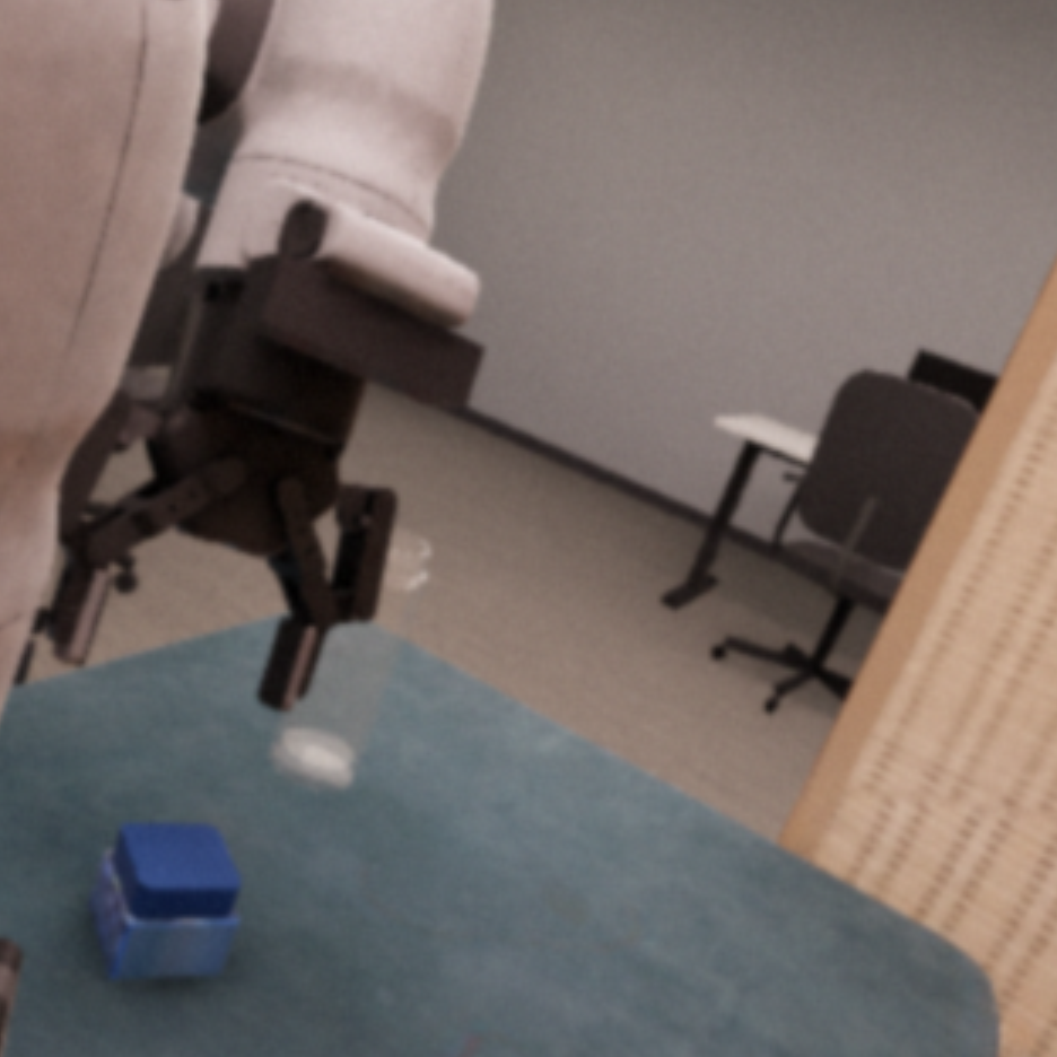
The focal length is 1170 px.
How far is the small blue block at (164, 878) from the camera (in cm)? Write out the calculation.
Physical span ≈ 7.9 cm
Edges: (164, 823), (164, 975)
Span in pixels = 975 - 823 = 152 px
Distance from the camera = focal length * physical span / span in pixels = 1170 * 7.9 / 152 = 60.8 cm
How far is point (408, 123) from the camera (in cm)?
46.4
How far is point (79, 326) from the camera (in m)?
0.19
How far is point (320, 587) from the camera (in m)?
0.49
